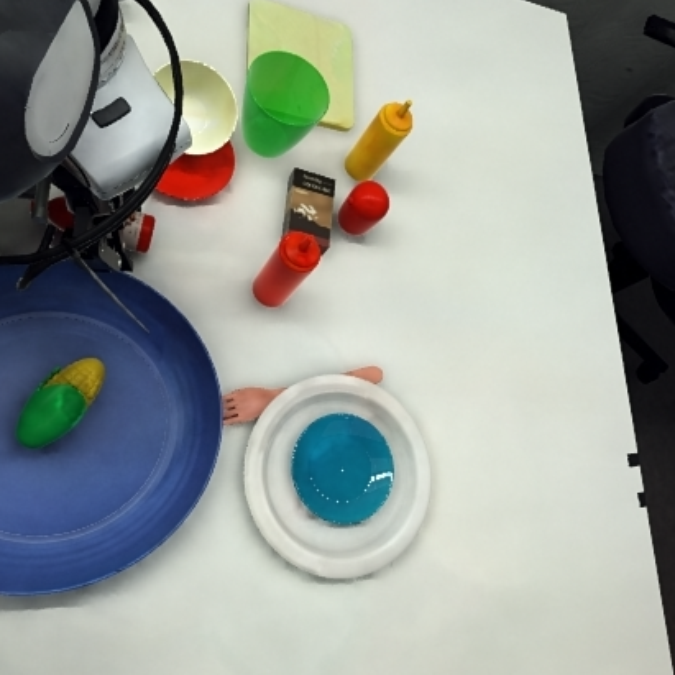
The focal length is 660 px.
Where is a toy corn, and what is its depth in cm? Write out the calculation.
Pixel: (71, 391)
Opposite edges: (41, 382), (78, 420)
Size in the image = √((78 - 41)² + (420 - 382)²) = 53 px
True size ≈ 3.9 cm
Depth = focal length × true size / size in the image = 660 × 3.9 / 53 = 48.6 cm
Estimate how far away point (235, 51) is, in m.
0.677
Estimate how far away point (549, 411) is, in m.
0.719
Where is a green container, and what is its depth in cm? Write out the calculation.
Pixel: (288, 94)
Opposite edges: (243, 135), (312, 65)
Size in the image = √((312 - 243)² + (135 - 65)²) = 98 px
True size ≈ 9.1 cm
Depth = focal length × true size / size in the image = 660 × 9.1 / 98 = 61.3 cm
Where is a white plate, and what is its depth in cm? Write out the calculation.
Pixel: (263, 493)
Opposite edges: (337, 374), (337, 578)
Size in the image = 578 - 374 = 204 px
True size ≈ 17.5 cm
Depth = focal length × true size / size in the image = 660 × 17.5 / 204 = 56.6 cm
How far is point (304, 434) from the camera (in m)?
0.583
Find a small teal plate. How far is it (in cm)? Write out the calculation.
Pixel: (355, 452)
Opposite edges: (342, 414), (342, 523)
Size in the image = 523 - 414 = 109 px
True size ≈ 9.6 cm
Depth = focal length × true size / size in the image = 660 × 9.6 / 109 = 58.1 cm
